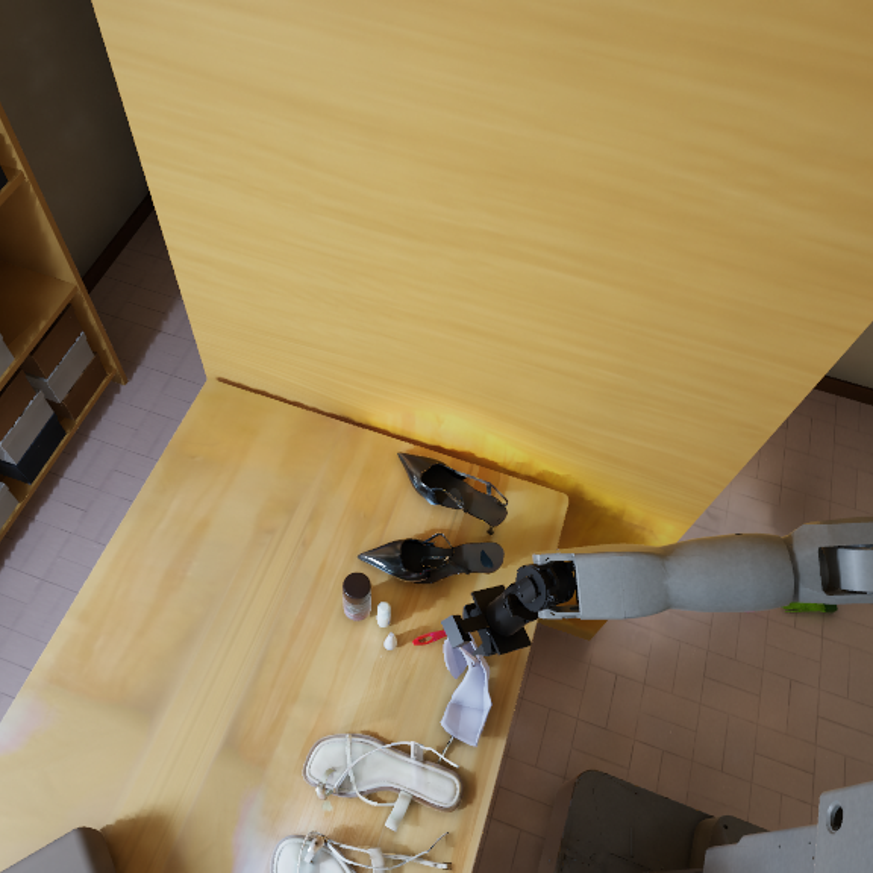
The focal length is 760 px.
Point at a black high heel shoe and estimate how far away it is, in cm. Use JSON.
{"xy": [432, 561], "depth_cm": 141.4}
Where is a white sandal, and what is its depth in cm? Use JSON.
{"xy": [300, 851], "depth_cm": 115.0}
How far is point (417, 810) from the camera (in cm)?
121.2
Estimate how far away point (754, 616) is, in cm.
221.3
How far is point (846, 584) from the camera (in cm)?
98.9
